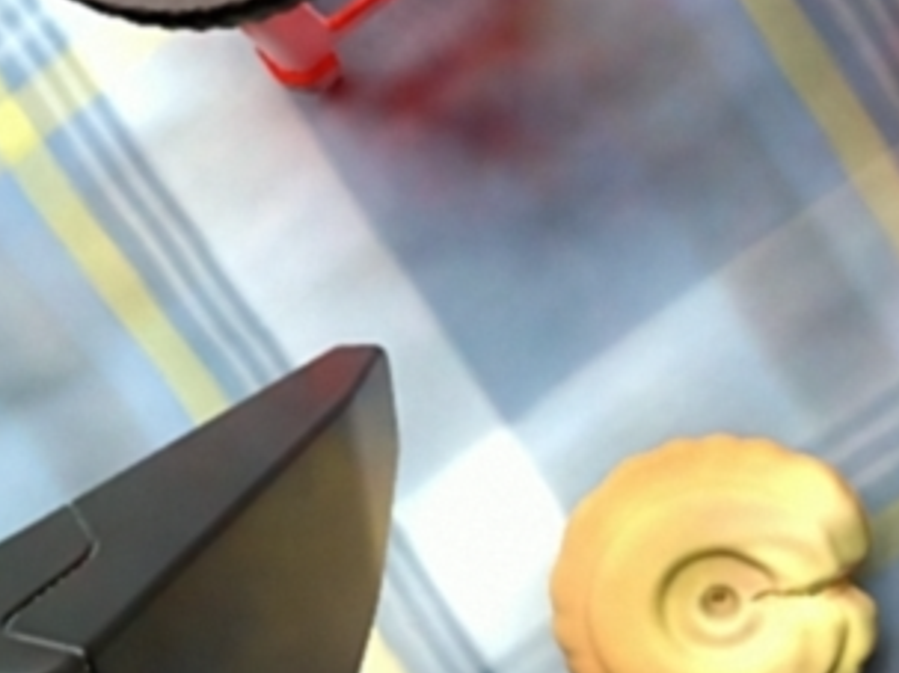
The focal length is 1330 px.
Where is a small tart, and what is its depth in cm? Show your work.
Location: (704, 564)
Endpoints: (552, 604), (848, 583)
Size in the image = sqrt((848 - 552)**2 + (604 - 583)**2) = 297 px
Real size ~ 3.8 cm
Depth = focal length * real size / size in the image = 1330 * 3.8 / 297 = 17.0 cm
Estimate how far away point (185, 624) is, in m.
0.070
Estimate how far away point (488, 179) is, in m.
0.168
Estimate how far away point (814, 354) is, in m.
0.168
